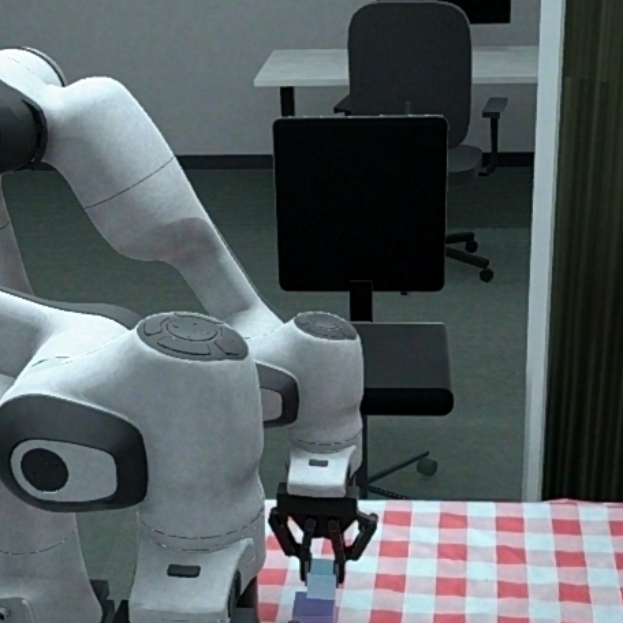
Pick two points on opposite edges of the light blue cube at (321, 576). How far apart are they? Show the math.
Physical span ≈ 4.9 cm
Opposite edges: (321, 559), (321, 599)
Apparent span = 599 − 559 = 40 px
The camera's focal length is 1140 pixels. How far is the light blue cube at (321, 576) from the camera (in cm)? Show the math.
Depth = focal length × physical span / apparent span = 1140 × 4.9 / 40 = 139.7 cm
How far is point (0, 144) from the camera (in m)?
1.099
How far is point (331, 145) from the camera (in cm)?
284.8
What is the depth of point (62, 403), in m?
0.718
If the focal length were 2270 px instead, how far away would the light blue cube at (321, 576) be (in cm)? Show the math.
Depth = focal length × physical span / apparent span = 2270 × 4.9 / 40 = 278.1 cm
